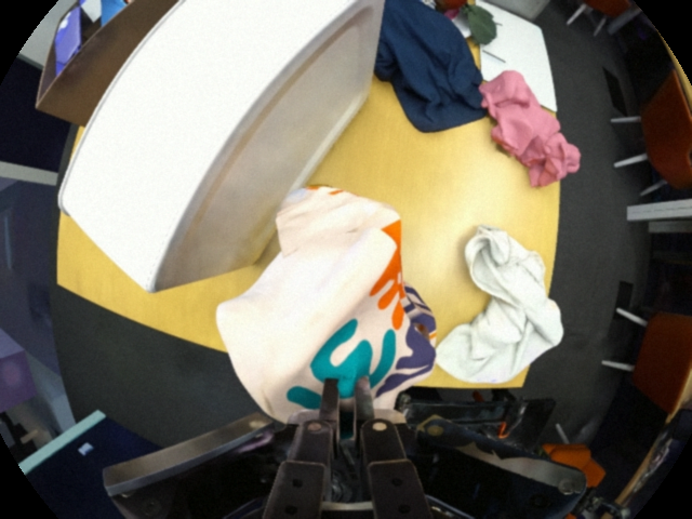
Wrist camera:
As the crow flies, the white cloth near (517,269) to the cream cloth near (319,285) is 407 mm.
From the viewpoint of this photo, the pink cloth near (522,109) is 359 mm away.
Of the white cloth near (517,269) and the spot at (158,132), the one in front from the camera's view is the spot at (158,132).
Depth comparison of the cream cloth near (319,285) and the spot at (174,42): the farther is the spot at (174,42).
